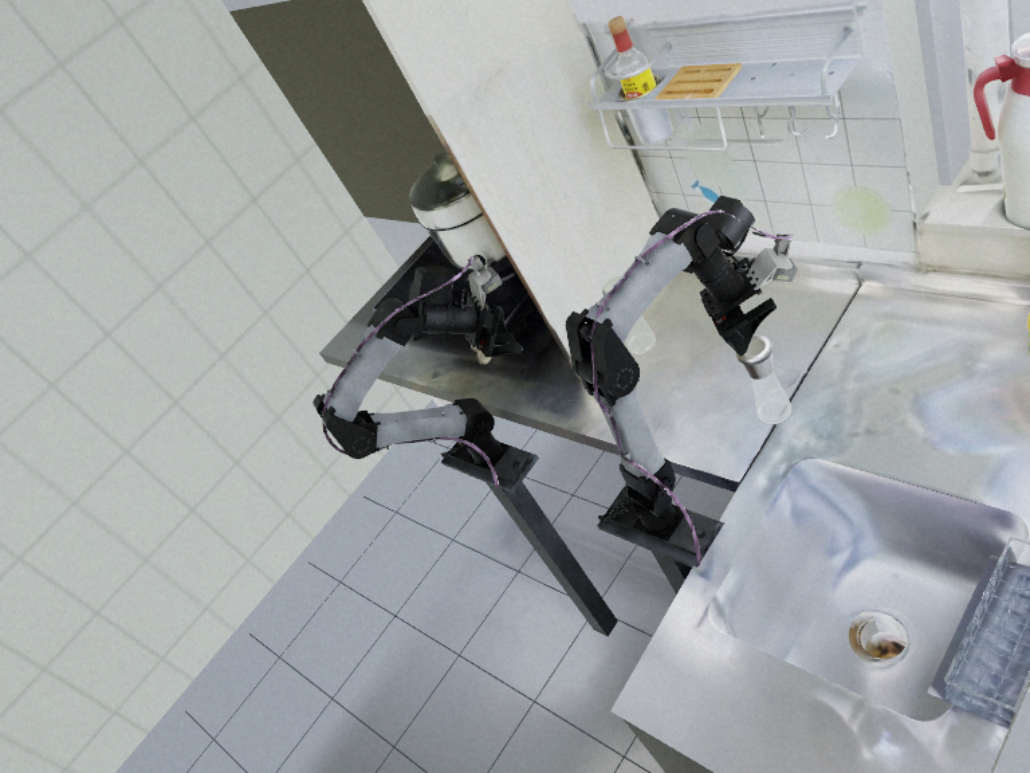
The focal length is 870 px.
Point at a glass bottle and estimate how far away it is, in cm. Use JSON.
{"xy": [628, 57], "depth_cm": 162.2}
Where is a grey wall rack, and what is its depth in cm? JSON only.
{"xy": [820, 40], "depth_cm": 144.5}
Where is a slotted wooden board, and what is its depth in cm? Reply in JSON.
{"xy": [699, 85], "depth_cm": 157.1}
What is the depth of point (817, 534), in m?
1.64
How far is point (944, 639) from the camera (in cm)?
143.9
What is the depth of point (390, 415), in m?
1.74
